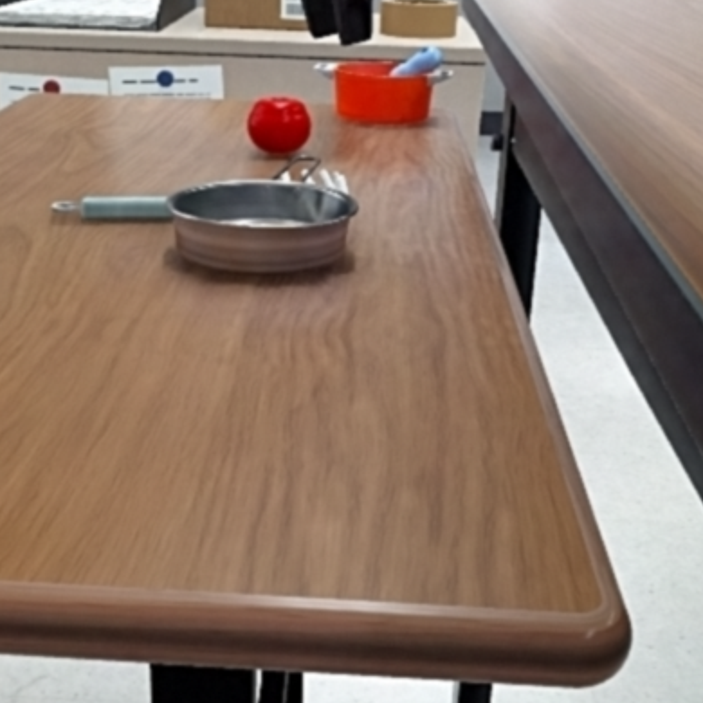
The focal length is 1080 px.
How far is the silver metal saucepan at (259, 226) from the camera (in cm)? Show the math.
Real size ≈ 9.7 cm
Opposite edges: (177, 249), (355, 200)
Size in the image = √((355 − 177)² + (249 − 200)²) = 185 px
Depth = focal length × real size ÷ size in the image = 1080 × 9.7 ÷ 185 = 56.6 cm
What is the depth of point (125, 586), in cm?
28.9
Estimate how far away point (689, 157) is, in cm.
36.2
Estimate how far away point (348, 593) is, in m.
0.289
